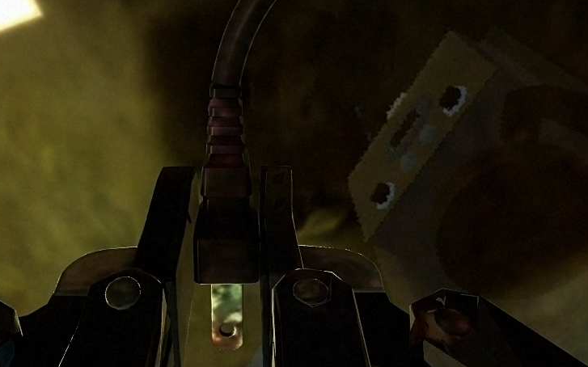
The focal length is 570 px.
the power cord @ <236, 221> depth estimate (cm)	11.0
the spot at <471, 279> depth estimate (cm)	16.2
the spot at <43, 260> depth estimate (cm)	14.9
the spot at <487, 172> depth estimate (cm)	14.5
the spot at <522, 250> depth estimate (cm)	15.8
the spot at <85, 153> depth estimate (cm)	13.4
